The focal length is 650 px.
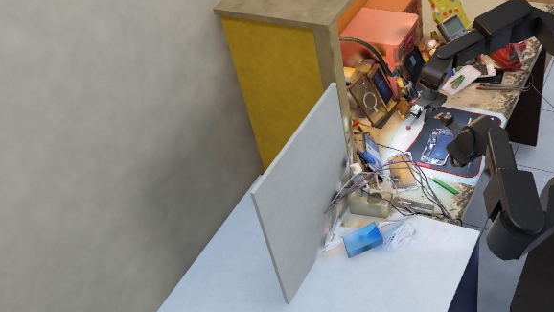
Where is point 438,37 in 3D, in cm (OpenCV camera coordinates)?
(59.1, -43.1, 233.8)

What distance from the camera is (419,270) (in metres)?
1.539

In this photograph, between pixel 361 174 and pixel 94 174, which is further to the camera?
pixel 361 174

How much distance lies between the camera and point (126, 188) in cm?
142.0

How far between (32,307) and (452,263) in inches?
36.74

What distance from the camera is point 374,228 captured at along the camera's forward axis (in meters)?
1.631

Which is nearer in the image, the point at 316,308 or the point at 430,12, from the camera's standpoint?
the point at 316,308

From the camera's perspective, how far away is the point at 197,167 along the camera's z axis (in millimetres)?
1626

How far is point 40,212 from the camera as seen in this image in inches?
48.50

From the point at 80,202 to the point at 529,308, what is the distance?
4.735ft

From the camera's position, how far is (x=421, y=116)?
207.9 centimetres

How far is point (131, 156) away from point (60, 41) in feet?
1.025

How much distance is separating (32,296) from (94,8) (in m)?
0.558

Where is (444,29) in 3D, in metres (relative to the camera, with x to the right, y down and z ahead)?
(0.573, -0.433, 2.189)

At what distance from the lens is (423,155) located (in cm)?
193.7

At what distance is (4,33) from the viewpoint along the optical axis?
3.567 feet

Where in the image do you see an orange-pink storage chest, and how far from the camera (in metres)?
(380, 0), 2.245 metres

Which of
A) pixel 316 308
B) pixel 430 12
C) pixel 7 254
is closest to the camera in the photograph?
pixel 7 254
